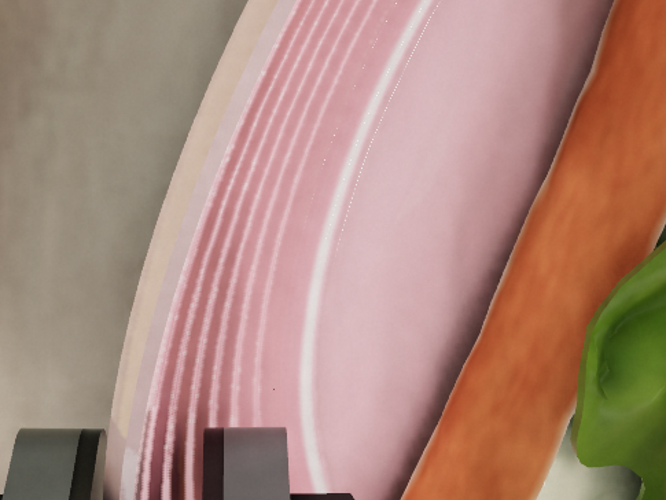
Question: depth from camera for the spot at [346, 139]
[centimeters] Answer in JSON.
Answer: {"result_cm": 12.3}

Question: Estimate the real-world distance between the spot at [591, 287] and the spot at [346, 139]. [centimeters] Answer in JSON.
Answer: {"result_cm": 2.8}

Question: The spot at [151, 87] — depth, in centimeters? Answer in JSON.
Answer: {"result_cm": 13.2}

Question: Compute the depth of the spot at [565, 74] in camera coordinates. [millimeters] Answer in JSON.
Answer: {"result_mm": 134}

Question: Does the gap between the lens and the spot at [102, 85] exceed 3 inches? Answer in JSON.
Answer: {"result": true}

